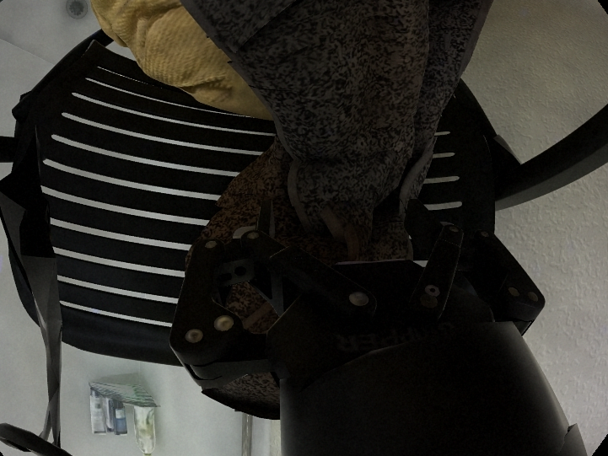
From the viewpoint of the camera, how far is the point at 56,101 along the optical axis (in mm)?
144

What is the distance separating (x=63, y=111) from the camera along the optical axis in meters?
0.155

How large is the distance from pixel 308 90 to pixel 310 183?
0.059m

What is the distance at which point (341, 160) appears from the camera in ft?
0.538

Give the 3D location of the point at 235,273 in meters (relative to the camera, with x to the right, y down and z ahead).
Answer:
(-0.030, 0.020, 0.111)

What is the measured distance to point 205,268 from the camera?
9.2cm

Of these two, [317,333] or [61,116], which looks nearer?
[317,333]

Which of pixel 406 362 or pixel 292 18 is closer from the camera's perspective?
pixel 406 362

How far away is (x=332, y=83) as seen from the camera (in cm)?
12.6

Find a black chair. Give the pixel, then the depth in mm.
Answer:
[33, 113], 129 mm

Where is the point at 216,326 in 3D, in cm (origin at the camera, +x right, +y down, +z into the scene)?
(-2.6, 2.9, 6.9)

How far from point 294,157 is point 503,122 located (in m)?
0.375

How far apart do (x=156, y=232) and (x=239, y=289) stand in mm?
110

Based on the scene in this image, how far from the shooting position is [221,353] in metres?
0.068

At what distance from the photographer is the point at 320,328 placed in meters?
0.073

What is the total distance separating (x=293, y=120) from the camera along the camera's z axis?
0.146 metres

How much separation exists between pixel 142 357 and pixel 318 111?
0.272 meters

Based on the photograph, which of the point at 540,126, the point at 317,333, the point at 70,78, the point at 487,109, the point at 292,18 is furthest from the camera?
the point at 487,109
